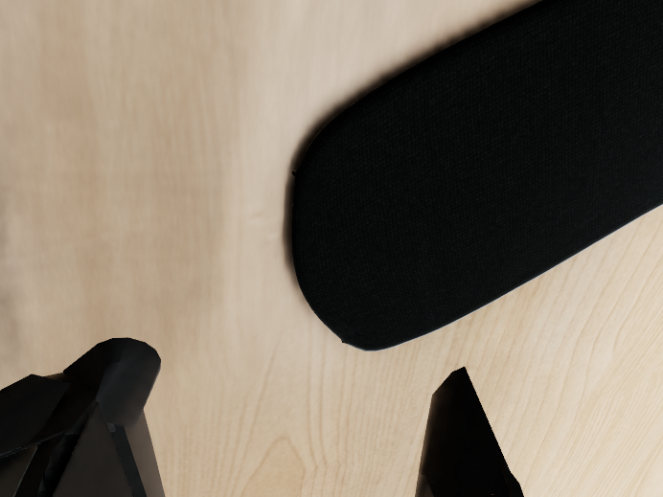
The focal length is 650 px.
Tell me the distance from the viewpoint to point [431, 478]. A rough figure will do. 10 cm
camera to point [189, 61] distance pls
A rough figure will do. 12 cm
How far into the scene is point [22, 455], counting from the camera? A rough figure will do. 7 cm
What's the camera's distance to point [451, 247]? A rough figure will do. 17 cm
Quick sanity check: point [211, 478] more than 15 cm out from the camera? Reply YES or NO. YES
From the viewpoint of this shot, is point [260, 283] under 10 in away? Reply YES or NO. YES
